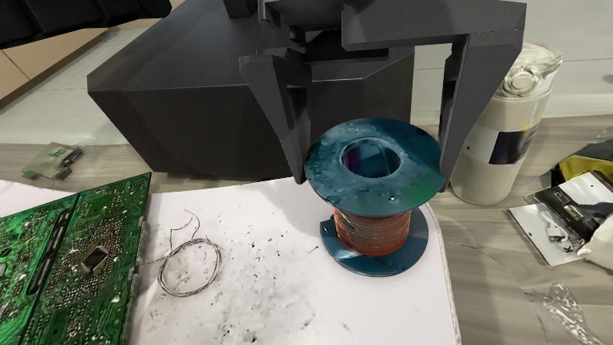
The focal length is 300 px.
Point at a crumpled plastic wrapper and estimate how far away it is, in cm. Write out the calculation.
Pixel: (560, 298)
Endpoints: (561, 325), (583, 311)
Size in pixels = √((583 - 561)² + (325 - 311)²) = 26 px
Physical size ≈ 3.4 cm
Distance = focal length × physical size / size in pixels = 300 × 3.4 / 26 = 39.2 cm
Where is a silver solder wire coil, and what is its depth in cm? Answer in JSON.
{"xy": [170, 256], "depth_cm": 23.9}
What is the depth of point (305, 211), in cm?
24.5
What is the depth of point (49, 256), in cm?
25.1
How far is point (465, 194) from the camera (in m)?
0.494
